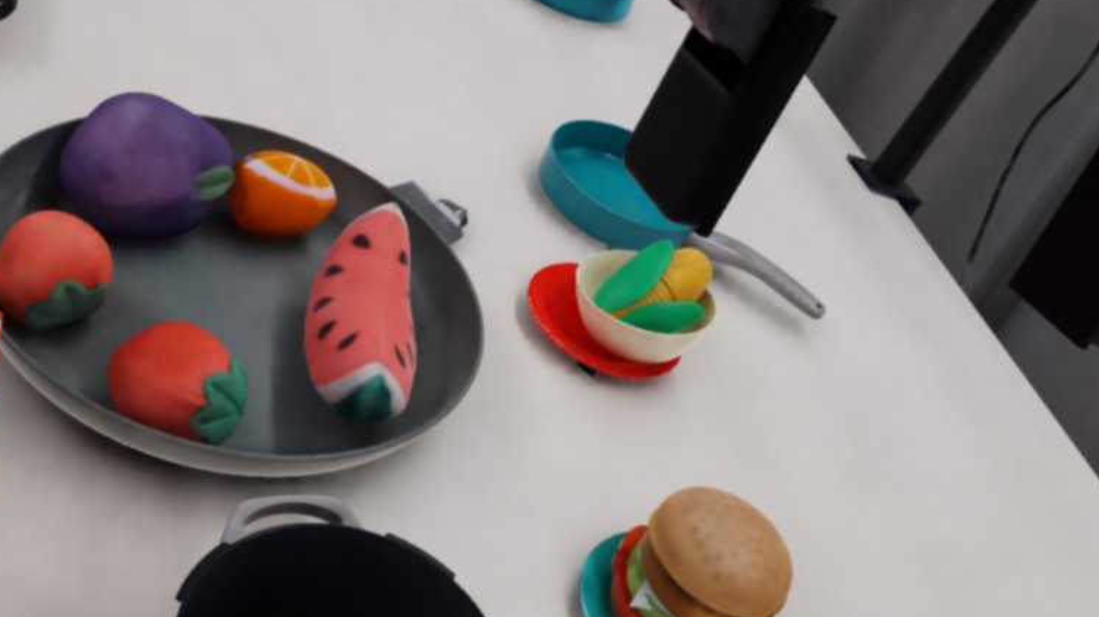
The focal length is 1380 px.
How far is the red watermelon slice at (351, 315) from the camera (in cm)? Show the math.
True size ≈ 5.1 cm
Edge pixels: (304, 318), (411, 312)
Size in pixels = √((411 - 304)² + (318 - 312)²) = 107 px
Distance = focal length × true size / size in pixels = 1380 × 5.1 / 107 = 65.8 cm
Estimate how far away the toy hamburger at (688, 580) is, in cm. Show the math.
True size ≈ 7.4 cm
Edge pixels: (618, 550), (773, 616)
Size in pixels = √((773 - 618)² + (616 - 550)²) = 168 px
Distance = focal length × true size / size in pixels = 1380 × 7.4 / 168 = 60.8 cm
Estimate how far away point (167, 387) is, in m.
0.565
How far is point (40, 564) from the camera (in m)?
0.527
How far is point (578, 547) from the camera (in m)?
0.646
